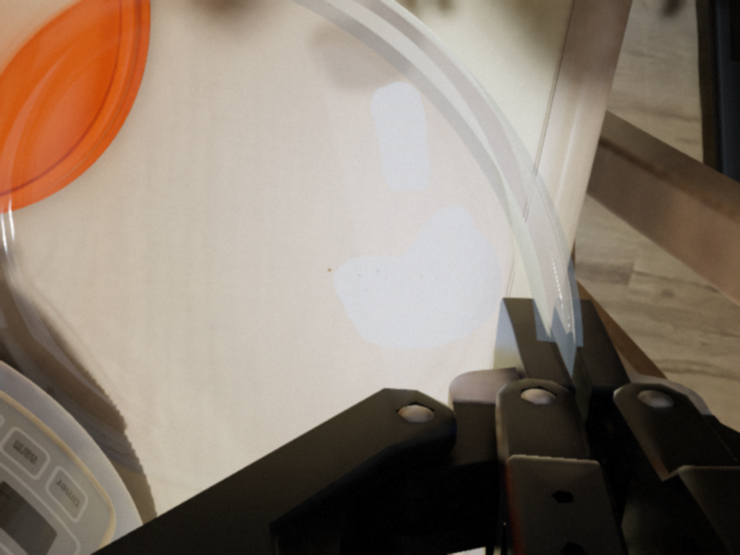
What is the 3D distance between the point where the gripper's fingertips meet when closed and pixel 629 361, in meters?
0.299

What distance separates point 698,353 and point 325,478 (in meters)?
1.207

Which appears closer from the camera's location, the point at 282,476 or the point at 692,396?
the point at 282,476

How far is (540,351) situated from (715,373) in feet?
3.882

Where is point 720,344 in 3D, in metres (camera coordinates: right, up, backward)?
(0.484, -0.093, -1.213)

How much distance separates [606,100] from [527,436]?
0.794 ft

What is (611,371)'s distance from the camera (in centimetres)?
13.9

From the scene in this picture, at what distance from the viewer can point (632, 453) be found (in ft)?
0.391

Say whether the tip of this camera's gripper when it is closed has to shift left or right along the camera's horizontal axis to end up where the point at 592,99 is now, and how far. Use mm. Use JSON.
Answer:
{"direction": "right", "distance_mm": 49}

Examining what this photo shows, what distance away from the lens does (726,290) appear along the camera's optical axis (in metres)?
0.321

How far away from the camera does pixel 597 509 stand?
95 mm

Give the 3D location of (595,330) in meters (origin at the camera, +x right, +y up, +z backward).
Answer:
(0.040, -0.009, -0.154)

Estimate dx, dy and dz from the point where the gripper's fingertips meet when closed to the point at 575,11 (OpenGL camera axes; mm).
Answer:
(39, 106, -136)

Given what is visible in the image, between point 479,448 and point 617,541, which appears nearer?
point 617,541

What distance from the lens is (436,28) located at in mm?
310

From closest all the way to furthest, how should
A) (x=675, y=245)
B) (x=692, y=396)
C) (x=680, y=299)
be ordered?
(x=692, y=396), (x=675, y=245), (x=680, y=299)

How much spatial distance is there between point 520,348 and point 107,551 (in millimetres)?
77

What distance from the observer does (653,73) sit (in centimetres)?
108.0

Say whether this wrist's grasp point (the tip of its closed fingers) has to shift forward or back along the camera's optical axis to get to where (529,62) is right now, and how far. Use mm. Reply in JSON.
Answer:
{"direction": "forward", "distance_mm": 142}

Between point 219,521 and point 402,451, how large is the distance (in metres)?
0.026

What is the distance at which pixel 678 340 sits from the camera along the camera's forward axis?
1.211 meters

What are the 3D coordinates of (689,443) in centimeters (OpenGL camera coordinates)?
(4.2, -2.2, -11.6)

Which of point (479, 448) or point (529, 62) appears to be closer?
point (479, 448)

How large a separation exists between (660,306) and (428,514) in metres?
1.138

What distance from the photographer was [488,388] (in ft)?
0.455

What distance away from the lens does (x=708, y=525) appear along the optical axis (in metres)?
0.096

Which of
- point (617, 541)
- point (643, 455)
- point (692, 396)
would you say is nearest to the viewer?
point (617, 541)
